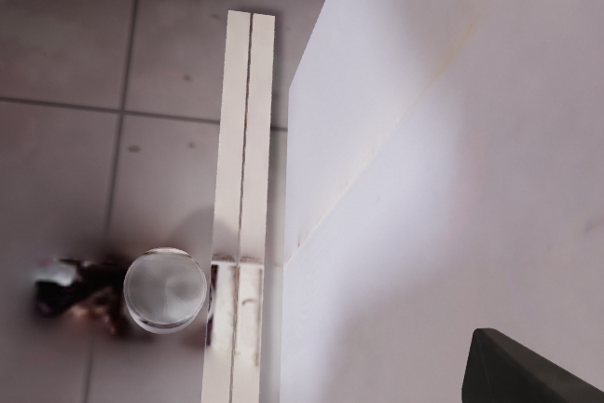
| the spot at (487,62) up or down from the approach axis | down |
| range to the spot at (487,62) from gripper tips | 12.9 inches |
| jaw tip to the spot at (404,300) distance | 15.3 inches |
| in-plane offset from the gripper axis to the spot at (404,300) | right: 4.8 inches; down: 8.4 inches |
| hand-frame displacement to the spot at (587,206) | right: 6.0 inches; down: 2.4 inches; forward: 6.4 inches |
